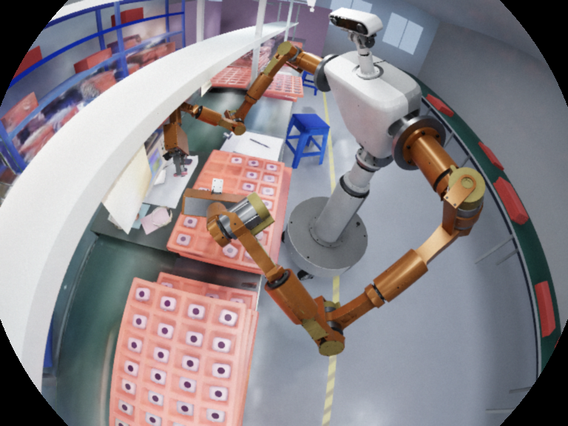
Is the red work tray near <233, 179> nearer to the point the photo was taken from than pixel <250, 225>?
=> No.
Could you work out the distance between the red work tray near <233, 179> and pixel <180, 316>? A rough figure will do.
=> Around 55 cm.
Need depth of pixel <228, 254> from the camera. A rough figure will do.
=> Its depth is about 62 cm.
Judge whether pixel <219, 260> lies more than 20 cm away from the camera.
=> Yes.
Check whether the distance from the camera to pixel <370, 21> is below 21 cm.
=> No.
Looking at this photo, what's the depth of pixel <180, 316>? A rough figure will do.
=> It's roughly 44 cm from the lens.
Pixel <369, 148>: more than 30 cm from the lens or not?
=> Yes.
